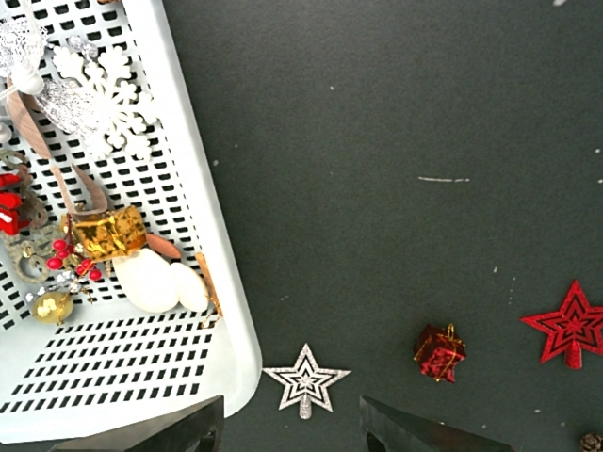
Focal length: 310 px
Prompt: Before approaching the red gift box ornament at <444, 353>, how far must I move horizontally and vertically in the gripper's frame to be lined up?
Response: 13.0 cm right, 3.5 cm down

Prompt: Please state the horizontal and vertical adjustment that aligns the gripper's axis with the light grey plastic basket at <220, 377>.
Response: 5.6 cm left, 3.3 cm down

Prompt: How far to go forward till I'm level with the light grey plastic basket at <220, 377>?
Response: 9.3 cm

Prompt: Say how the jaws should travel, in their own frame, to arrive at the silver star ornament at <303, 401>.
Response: 0.7 cm right, 11.3 cm down, 20.0 cm forward

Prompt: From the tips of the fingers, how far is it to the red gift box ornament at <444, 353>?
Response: 19.3 cm

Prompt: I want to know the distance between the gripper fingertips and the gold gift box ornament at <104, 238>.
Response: 19.5 cm

